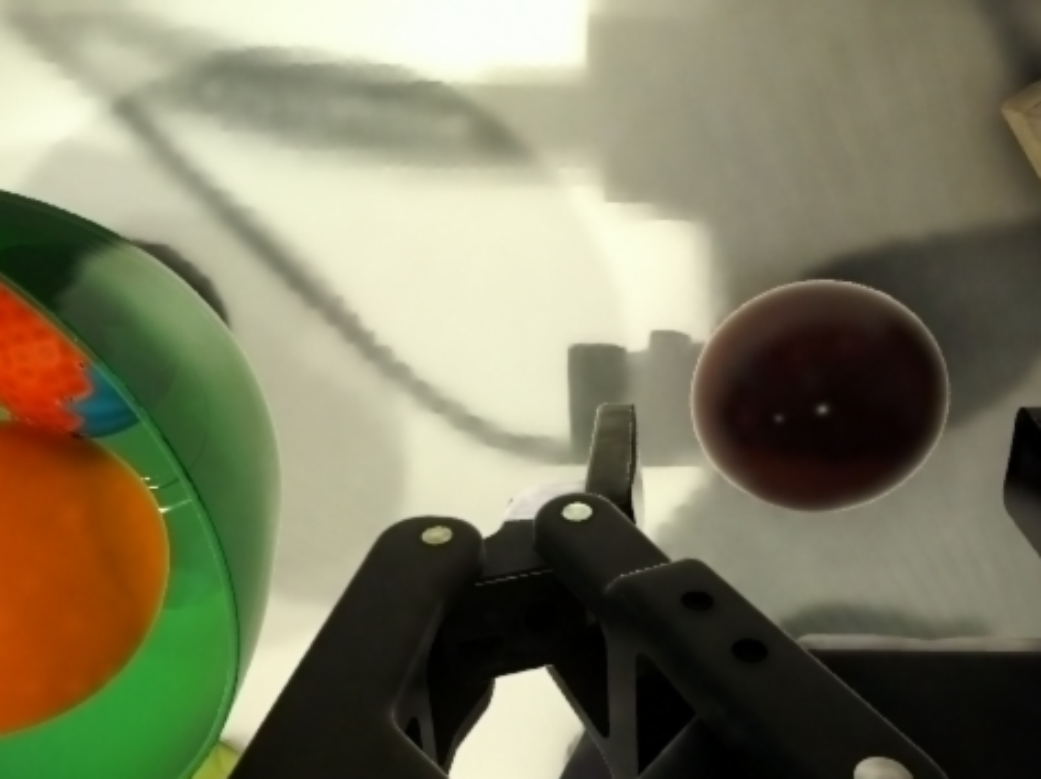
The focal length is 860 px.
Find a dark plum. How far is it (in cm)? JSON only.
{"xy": [866, 421], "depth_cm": 17.1}
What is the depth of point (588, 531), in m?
0.11
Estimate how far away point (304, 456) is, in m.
0.24
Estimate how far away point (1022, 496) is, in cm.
15.6
